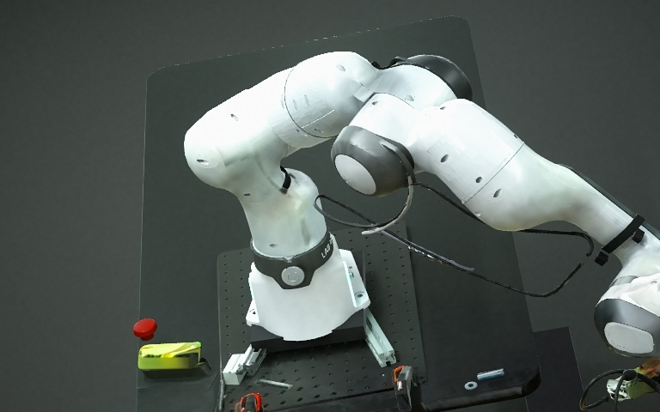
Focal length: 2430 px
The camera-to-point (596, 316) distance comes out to 10 feet.
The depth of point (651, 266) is 10 feet.
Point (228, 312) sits 12 feet from the camera.
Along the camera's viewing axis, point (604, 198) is 10 feet out.
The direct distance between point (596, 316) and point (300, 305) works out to 2 feet.
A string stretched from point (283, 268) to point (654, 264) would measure 2 feet.
